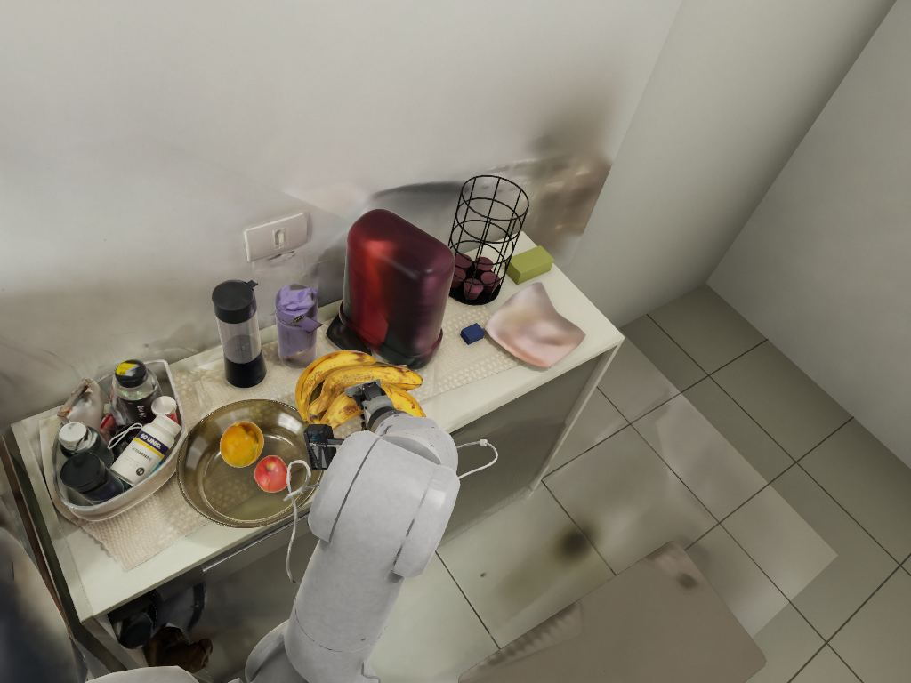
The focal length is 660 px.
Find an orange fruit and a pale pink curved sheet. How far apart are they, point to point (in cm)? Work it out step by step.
Orange fruit: pixel (234, 444), depth ≈ 114.6 cm
Pale pink curved sheet: pixel (541, 331), depth ≈ 146.6 cm
Offset in the image plane ≈ 61.2 cm
Depth offset = 146.6 − 114.6 = 32.0 cm
Straight-line distance = √(offset in the image plane² + depth offset²) = √(61.2² + 32.0²) = 69.1 cm
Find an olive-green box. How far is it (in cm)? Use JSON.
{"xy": [520, 270], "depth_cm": 157.8}
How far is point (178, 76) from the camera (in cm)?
91.2
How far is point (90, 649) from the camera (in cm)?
113.6
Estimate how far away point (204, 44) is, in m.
0.90
